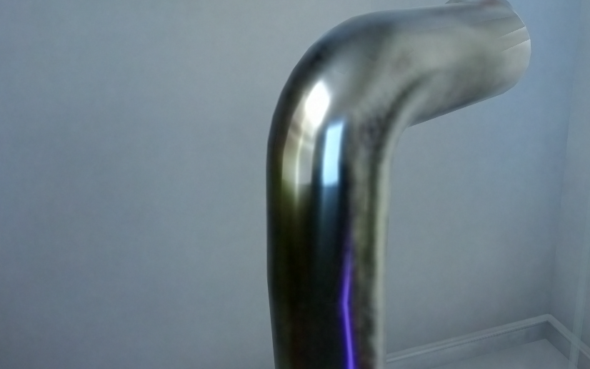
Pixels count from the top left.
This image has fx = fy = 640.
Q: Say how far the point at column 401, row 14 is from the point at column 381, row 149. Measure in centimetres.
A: 2.2
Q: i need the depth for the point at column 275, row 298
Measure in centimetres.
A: 9.8
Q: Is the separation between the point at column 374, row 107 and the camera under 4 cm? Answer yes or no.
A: no
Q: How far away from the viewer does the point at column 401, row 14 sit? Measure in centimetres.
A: 9.5
